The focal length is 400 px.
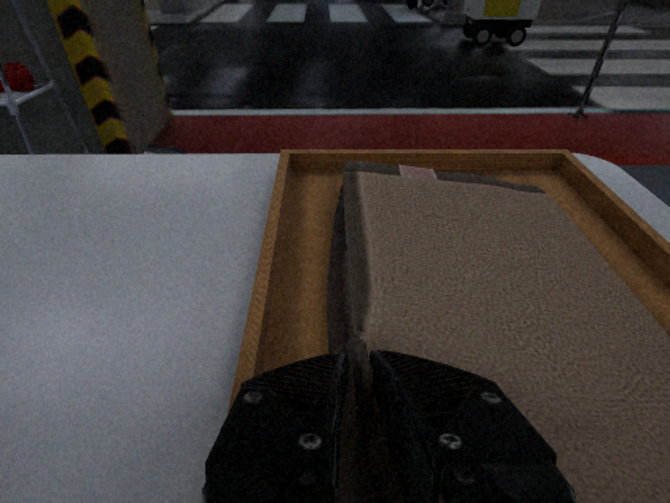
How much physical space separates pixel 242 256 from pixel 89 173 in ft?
0.664

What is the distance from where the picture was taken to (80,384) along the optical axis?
19.9cm

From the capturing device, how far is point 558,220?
0.271 meters

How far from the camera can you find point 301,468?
0.075 meters

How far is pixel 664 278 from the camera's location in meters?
0.248

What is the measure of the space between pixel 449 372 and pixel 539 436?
3.7 cm

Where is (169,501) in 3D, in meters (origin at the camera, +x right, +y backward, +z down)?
(-0.067, -0.159, 0.100)

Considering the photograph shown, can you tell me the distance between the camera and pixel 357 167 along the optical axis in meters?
0.297

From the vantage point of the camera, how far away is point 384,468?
130 mm

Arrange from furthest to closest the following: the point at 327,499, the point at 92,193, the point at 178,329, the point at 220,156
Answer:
the point at 220,156 > the point at 92,193 > the point at 178,329 > the point at 327,499

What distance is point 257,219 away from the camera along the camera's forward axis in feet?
1.028

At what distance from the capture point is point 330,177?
35.1 cm

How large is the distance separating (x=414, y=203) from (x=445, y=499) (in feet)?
0.700

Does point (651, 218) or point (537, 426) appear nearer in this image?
point (537, 426)

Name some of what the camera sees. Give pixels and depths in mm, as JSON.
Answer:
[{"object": "wooden tray wall", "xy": [340, 156], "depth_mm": 352}, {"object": "rack", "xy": [12, 102], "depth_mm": 1476}]

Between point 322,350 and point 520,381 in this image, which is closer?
point 520,381

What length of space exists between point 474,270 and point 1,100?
1.983 m

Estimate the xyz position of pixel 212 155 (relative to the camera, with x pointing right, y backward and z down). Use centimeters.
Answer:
(-12.4, -40.1, -9.8)
